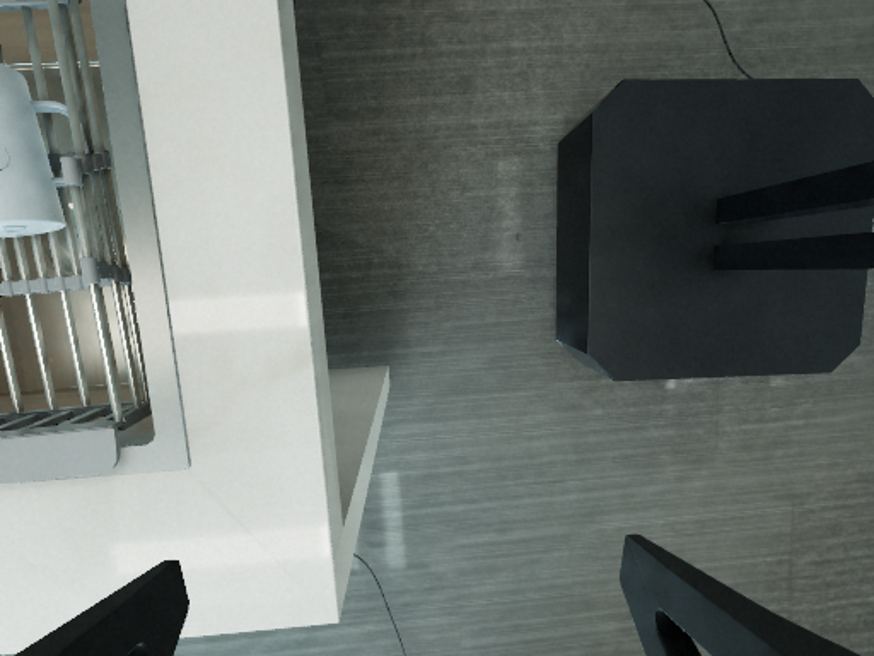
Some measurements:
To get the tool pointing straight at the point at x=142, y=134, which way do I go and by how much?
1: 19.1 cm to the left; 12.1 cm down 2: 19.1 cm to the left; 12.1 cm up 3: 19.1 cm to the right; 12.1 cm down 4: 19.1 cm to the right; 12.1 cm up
2: 19.1 cm to the left; 12.1 cm up
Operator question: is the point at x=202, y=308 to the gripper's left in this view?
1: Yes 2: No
1: Yes
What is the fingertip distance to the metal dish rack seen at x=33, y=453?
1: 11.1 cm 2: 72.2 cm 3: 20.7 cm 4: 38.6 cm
4: 38.6 cm
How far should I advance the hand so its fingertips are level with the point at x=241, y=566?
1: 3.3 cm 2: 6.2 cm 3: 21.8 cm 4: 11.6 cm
3: 21.8 cm
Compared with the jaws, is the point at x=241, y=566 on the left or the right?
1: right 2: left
2: left
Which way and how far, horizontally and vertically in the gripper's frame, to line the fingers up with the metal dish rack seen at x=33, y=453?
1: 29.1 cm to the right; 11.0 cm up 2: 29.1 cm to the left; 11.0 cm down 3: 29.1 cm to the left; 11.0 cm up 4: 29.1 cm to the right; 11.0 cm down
2: 29.1 cm to the left; 11.0 cm down
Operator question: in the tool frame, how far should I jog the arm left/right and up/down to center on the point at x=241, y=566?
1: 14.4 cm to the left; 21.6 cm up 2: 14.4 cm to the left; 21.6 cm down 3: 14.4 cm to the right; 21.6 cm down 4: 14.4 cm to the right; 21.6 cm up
2: 14.4 cm to the left; 21.6 cm down
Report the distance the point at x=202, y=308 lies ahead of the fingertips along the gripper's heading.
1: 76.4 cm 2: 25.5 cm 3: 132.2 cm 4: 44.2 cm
2: 25.5 cm
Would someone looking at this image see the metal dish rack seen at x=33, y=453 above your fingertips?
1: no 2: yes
2: yes
